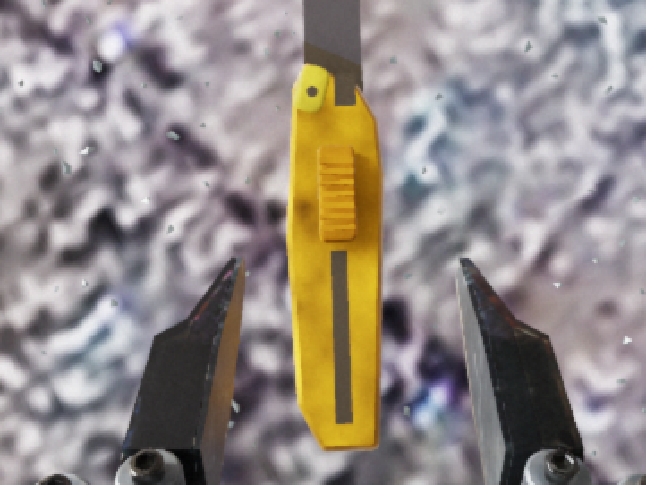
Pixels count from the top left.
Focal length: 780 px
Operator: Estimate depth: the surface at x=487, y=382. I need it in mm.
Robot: Close to 138mm.
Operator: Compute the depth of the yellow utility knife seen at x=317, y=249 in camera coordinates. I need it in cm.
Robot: Approximately 20.7cm.
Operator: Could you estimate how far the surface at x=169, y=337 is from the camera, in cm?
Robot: Somewhere near 14.4cm.
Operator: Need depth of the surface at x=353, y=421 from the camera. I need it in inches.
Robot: Depth: 7.9in.
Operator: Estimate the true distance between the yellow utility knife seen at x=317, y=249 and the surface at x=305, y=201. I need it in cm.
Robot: Roughly 1.4cm in a straight line.
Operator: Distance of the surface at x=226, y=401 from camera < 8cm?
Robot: no
